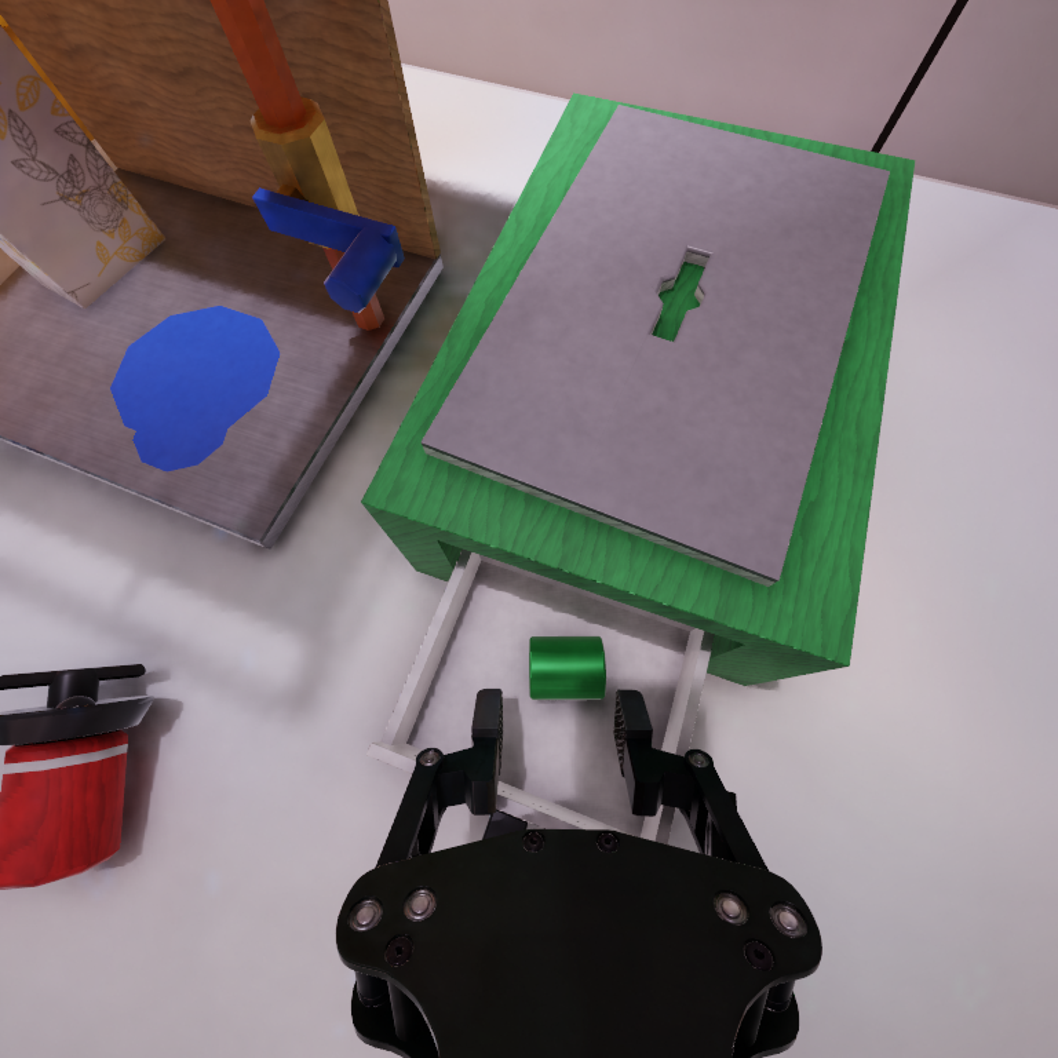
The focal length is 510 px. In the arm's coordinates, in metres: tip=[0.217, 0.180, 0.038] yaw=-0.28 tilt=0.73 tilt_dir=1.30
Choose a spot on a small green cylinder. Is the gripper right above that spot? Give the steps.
Small green cylinder: pixel (565, 666)
Going straight down, the gripper lands at: (556, 720)
Error right in the picture ≈ 0.002 m
Error up in the picture ≈ 0.017 m
Picture right, in the arm's axes = (cos(yaw), sin(yaw)) = (cos(-0.28), sin(-0.28)) = (0.961, -0.276)
Picture up, in the arm's axes = (-sin(yaw), cos(yaw)) = (0.276, 0.961)
Move = error right · picture right + error up · picture up = 0.002 · (0.961, -0.276) + 0.017 · (0.276, 0.961) = (0.007, 0.016) m
Goal = tip + move = (0.217, 0.180) + (0.007, 0.016) = (0.224, 0.196) m
Length of the move = √(0.007² + 0.016²) = 0.017 m
Lined up (within 0.02 m)? 0.017 < 0.02, so yes
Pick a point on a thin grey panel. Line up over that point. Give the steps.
Thin grey panel: pixel (794, 233)
Going straight down, the gripper lands at: (556, 720)
Error right in the picture ≈ 0.086 m
Error up in the picture ≈ 0.164 m
Picture right, in the arm's axes = (cos(yaw), sin(yaw)) = (cos(-0.28), sin(-0.28)) = (0.961, -0.276)
Picture up, in the arm's axes = (-sin(yaw), cos(yaw)) = (0.276, 0.961)
Move = error right · picture right + error up · picture up = 0.086 · (0.961, -0.276) + 0.164 · (0.276, 0.961) = (0.128, 0.134) m
Goal = tip + move = (0.217, 0.180) + (0.128, 0.134) = (0.345, 0.314) m
Length of the move = √(0.128² + 0.134²) = 0.185 m
Already lined up (within 0.02 m)? 0.185 ≥ 0.02, so no
